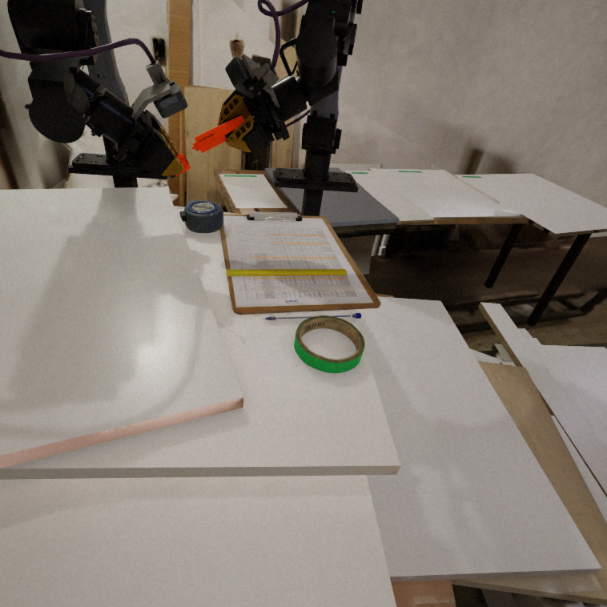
the orange highlighter @ (x=217, y=135) observed depth:
615 mm
nearer the camera, the yellow tube @ (x=322, y=272) or the ballpoint pen @ (x=295, y=318):
the ballpoint pen
nearest to cam (the clipboard @ (x=311, y=241)|the green tape roll @ (x=338, y=366)):
the green tape roll
closer: the point at (x=298, y=82) or the point at (x=313, y=30):
the point at (x=313, y=30)
